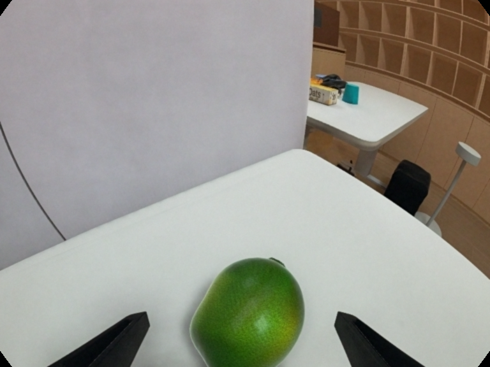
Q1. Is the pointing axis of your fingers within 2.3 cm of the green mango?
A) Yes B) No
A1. A)

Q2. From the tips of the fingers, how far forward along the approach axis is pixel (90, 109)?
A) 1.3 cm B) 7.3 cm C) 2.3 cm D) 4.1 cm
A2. B)

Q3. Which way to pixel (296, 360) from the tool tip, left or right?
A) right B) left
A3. A)

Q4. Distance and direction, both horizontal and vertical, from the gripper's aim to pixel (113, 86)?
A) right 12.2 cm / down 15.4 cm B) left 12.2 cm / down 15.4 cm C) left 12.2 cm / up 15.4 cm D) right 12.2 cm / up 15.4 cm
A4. C)

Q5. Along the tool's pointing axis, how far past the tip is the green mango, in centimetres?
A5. 0.9 cm.

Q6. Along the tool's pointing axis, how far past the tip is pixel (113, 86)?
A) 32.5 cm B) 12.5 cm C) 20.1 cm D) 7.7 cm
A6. D)

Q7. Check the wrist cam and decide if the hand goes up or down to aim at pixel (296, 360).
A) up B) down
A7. B)

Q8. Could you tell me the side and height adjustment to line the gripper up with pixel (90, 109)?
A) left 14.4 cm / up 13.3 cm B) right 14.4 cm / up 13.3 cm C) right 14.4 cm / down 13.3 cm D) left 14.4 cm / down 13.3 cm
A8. A)

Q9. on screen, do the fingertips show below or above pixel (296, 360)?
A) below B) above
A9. B)

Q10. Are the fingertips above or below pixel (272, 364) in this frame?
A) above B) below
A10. A)

